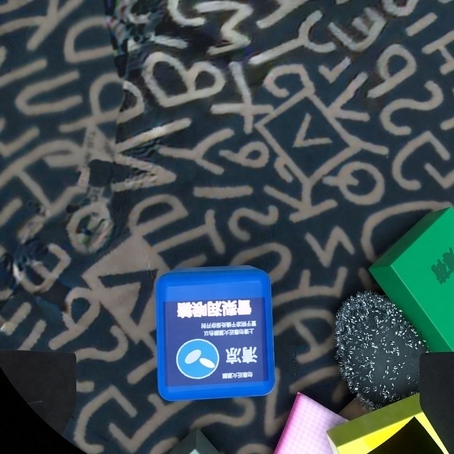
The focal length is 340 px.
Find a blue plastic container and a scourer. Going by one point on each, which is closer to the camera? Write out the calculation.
Blue plastic container: at (197, 321), depth ≈ 14.8 cm
Scourer: at (369, 339), depth ≈ 18.1 cm
Comparison: 14.8 < 18.1
Closer to the camera: blue plastic container
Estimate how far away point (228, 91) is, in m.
0.214
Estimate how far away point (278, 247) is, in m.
0.209
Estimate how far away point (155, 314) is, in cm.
20.3
